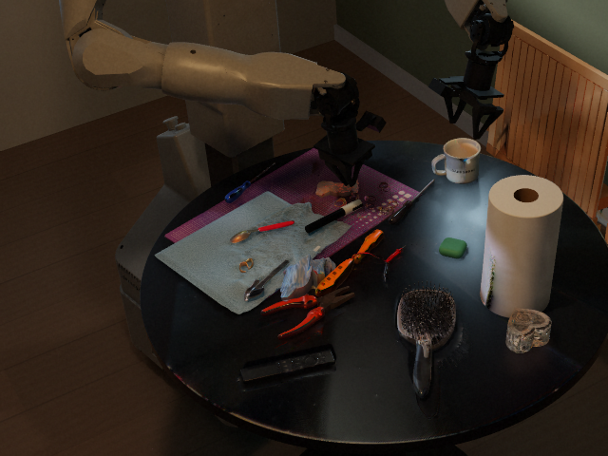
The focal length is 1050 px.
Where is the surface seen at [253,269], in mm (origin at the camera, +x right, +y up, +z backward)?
(-98, -80, -2024)

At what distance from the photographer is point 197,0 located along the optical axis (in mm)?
2133

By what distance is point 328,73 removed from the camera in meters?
1.912

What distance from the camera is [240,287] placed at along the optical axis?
1976mm

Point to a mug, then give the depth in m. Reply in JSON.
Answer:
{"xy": [455, 169], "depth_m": 2.190}

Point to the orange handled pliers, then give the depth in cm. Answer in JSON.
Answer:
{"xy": [305, 301], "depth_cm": 192.6}

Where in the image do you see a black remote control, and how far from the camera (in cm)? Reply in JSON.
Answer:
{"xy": [257, 370], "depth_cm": 180.2}

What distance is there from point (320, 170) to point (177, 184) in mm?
553

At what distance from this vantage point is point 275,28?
89.33 inches

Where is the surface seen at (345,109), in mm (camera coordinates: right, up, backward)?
(79, 225, -1999)

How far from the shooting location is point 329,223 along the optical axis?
6.979 feet

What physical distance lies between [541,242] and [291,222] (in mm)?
555

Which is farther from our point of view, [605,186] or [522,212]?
[605,186]

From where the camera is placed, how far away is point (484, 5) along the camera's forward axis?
6.733 feet

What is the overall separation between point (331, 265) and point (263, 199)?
0.278 metres

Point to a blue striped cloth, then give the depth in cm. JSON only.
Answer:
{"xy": [302, 273], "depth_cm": 196.1}

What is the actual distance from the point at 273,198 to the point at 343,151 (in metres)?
0.265

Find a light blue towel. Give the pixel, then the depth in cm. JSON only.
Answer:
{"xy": [206, 265], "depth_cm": 204.4}

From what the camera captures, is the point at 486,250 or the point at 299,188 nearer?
the point at 486,250

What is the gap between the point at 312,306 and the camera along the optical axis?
6.338ft

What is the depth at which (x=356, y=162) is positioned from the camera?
203.0 centimetres

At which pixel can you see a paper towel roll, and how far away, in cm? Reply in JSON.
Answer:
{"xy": [516, 245], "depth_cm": 177.5}

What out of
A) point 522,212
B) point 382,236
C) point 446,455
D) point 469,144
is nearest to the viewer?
point 522,212
